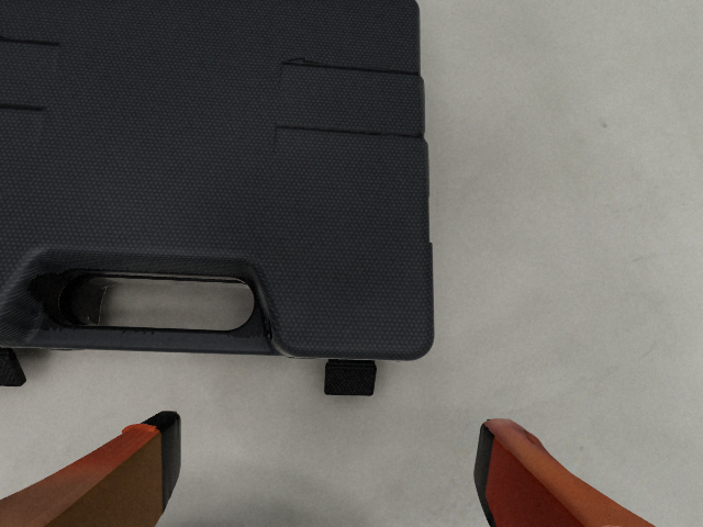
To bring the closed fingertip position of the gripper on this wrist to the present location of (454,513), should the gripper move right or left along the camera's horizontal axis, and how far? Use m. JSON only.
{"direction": "right", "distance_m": 0.063}

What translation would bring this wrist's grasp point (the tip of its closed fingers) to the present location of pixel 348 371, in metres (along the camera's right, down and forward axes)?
(0.004, 0.002, 0.082)

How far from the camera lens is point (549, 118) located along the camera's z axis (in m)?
0.260

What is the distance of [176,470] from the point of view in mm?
104

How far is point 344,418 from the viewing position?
20.8 centimetres

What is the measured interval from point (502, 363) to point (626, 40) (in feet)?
0.892

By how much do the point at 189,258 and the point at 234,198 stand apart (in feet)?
0.113

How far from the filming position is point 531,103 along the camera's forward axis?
0.859ft

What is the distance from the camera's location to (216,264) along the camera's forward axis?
0.545 ft

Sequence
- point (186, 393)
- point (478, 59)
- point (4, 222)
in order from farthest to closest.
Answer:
point (478, 59), point (186, 393), point (4, 222)

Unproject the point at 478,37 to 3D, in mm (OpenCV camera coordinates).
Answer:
(96, -170, 271)

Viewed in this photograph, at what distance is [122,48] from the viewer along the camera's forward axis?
7.11 inches

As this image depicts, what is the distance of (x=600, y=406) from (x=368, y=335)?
0.546 feet

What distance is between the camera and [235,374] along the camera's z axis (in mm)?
209

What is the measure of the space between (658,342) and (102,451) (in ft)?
0.967

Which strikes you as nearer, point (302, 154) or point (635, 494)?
point (302, 154)

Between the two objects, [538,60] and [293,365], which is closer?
[293,365]

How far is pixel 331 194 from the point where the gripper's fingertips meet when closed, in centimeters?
10.9

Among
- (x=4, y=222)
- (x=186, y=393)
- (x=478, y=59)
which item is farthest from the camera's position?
(x=478, y=59)

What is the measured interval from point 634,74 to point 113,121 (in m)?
0.353

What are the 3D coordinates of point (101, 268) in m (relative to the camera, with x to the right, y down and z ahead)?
(-0.119, 0.002, 0.171)

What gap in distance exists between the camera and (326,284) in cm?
16.3

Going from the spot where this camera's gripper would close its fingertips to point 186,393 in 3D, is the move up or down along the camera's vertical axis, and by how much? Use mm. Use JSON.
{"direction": "down", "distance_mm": 19}

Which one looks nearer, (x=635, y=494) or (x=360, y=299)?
(x=360, y=299)

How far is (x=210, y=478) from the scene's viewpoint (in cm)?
19.7

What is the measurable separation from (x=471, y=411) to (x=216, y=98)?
8.75 inches

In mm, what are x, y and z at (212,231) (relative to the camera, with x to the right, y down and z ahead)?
(-64, -15, 164)
